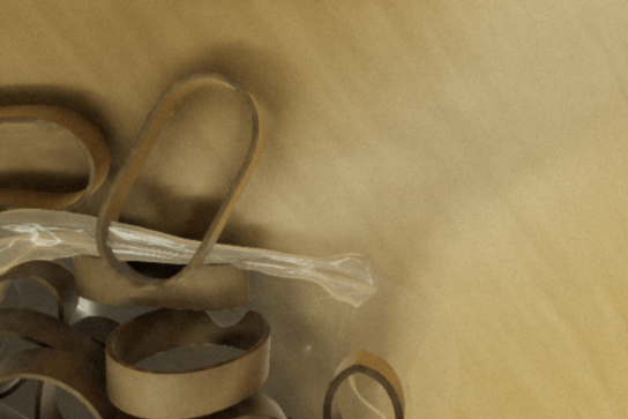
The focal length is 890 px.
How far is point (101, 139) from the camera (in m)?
0.210
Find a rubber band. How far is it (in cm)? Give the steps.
Pixel: (216, 393)
Edge pixels: (106, 364), (268, 364)
Size in the image = 268 - 106 = 162 px
True size: about 3.8 cm
Distance = focal length * true size / size in the image = 890 * 3.8 / 162 = 20.9 cm
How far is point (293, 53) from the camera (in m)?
0.204
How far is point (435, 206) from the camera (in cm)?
21.9
